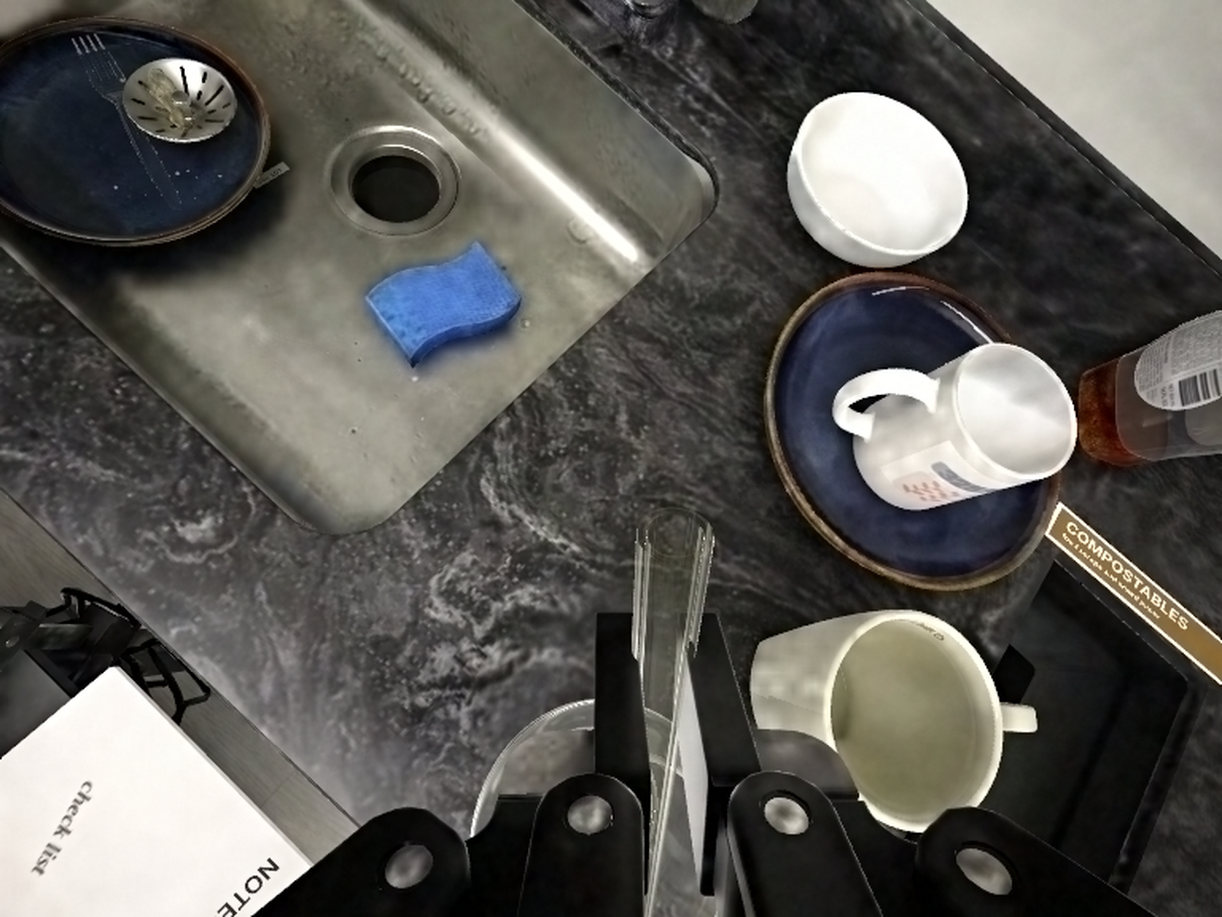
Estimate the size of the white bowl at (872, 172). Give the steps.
Physical size ≈ 13.6 cm
Edge pixels: (806, 115), (939, 248)
Apparent size = sqrt((939 - 806)^2 + (248 - 115)^2) = 188 px
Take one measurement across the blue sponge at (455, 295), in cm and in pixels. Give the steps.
Physical size ≈ 11.5 cm
Edge pixels: (385, 330), (502, 273)
Apparent size = sqrt((502 - 385)^2 + (330 - 273)^2) = 130 px
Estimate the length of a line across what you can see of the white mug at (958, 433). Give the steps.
Physical size ≈ 8.0 cm
Edge pixels: (941, 366), (974, 496)
Apparent size = sqrt((974 - 941)^2 + (496 - 366)^2) = 134 px
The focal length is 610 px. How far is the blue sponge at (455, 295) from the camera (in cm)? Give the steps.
Distance from the camera = focal length * physical size / apparent size = 610 * 11.5 / 130 = 54.0 cm
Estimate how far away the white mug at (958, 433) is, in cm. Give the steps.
Distance from the camera = focal length * physical size / apparent size = 610 * 8.0 / 134 = 36.4 cm
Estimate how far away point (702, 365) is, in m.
0.43
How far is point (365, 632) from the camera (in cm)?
33.9
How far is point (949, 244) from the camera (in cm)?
50.4
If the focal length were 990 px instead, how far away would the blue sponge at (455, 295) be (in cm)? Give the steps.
Distance from the camera = focal length * physical size / apparent size = 990 * 11.5 / 130 = 87.6 cm
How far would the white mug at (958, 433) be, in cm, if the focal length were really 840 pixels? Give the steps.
Distance from the camera = focal length * physical size / apparent size = 840 * 8.0 / 134 = 50.1 cm
